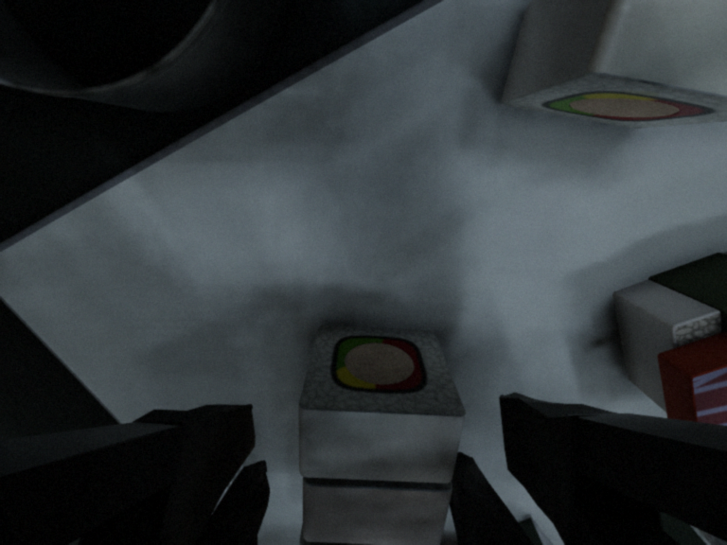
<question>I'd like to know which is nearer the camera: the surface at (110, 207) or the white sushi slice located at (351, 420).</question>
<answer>The white sushi slice located at (351, 420).</answer>
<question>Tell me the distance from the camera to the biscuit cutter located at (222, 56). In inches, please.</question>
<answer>2.8in.</answer>
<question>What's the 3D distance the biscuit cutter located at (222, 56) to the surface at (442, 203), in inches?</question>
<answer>2.5in.</answer>
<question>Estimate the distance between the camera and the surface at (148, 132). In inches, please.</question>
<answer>3.7in.</answer>
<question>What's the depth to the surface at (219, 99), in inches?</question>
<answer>3.6in.</answer>
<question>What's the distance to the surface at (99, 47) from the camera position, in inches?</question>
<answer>3.4in.</answer>
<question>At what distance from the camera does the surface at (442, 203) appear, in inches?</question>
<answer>3.6in.</answer>
